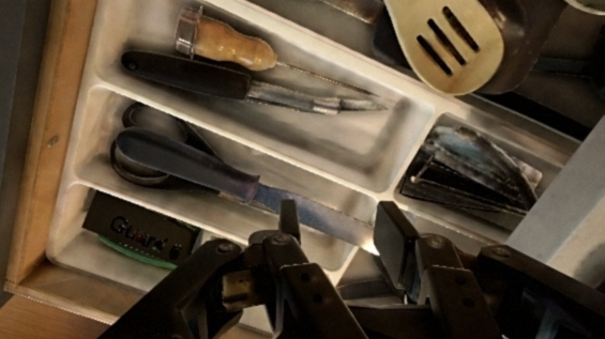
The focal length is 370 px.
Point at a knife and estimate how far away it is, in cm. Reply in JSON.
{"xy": [208, 166], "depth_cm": 33.2}
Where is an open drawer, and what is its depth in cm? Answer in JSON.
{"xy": [45, 72], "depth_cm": 25.9}
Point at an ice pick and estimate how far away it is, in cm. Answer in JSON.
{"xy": [208, 39], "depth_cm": 29.5}
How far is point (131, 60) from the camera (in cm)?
31.3
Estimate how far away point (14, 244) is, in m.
0.315
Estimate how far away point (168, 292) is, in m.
0.097
